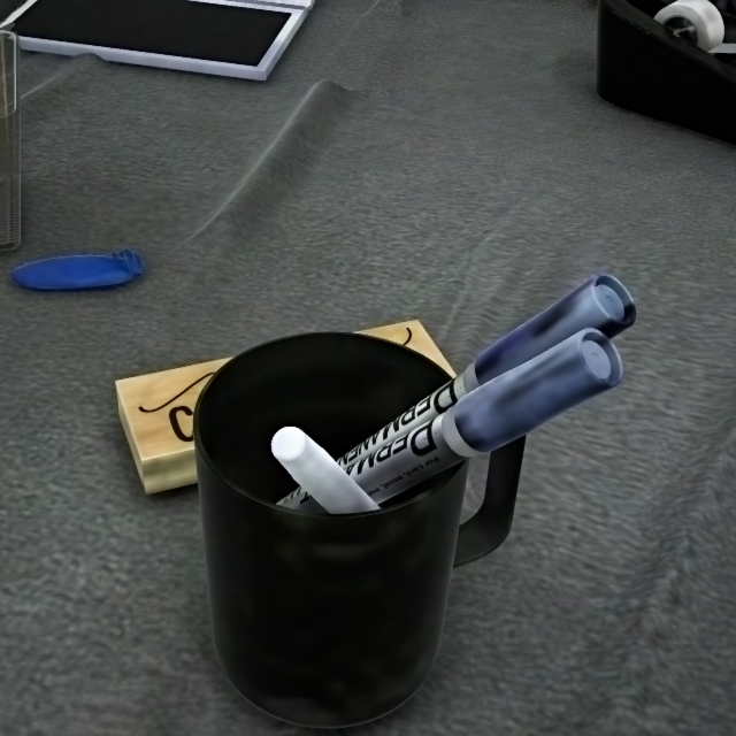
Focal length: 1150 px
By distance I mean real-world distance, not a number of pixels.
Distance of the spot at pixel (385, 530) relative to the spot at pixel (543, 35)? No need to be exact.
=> 24 inches.
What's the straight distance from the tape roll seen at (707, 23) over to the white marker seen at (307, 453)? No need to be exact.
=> 21 inches.
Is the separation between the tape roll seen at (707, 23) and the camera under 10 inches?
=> No.
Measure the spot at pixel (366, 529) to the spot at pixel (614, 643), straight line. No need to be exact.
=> 6 inches.
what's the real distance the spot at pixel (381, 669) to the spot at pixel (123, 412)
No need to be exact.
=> 7 inches.
